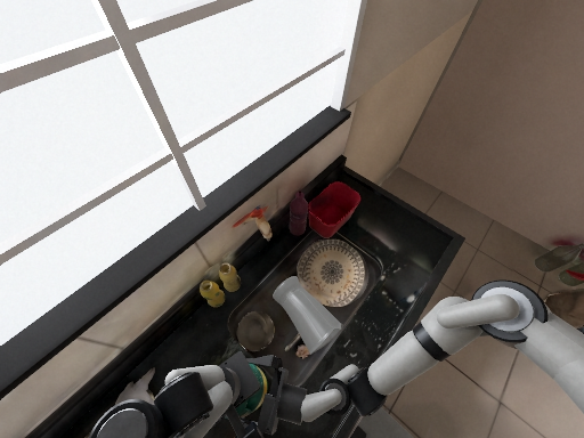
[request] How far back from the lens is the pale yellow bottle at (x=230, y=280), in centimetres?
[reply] 80
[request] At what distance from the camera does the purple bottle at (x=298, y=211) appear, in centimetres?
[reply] 86
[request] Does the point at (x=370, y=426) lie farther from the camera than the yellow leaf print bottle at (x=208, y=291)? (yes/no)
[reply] yes
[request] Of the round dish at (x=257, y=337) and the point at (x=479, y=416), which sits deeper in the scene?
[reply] point at (x=479, y=416)
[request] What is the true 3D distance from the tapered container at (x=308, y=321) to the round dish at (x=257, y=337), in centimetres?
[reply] 22
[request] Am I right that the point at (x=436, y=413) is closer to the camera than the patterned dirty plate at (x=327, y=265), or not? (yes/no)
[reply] no
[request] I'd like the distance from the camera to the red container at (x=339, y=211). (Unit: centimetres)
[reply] 106
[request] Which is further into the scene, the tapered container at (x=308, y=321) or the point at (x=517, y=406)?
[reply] point at (x=517, y=406)
